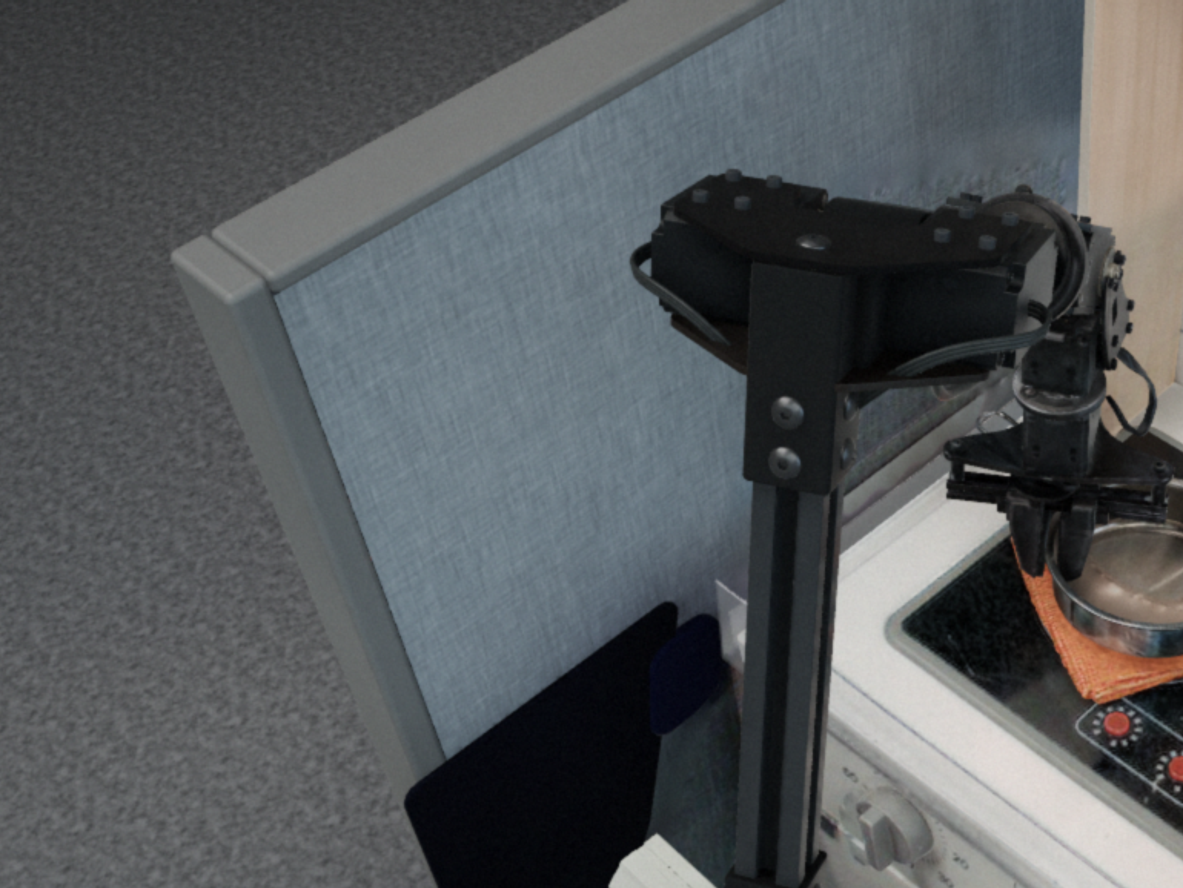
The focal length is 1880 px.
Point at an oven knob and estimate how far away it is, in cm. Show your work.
Location: (901, 839)
Edges: (883, 783), (904, 864)
Apparent size = √((904 − 883)² + (864 − 783)²) = 84 px
Physical size ≈ 4.1 cm
Depth = focal length × physical size / apparent size = 1880 × 4.1 / 84 = 91.8 cm
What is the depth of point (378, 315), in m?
0.75
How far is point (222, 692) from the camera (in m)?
1.74
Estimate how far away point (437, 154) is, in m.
0.74
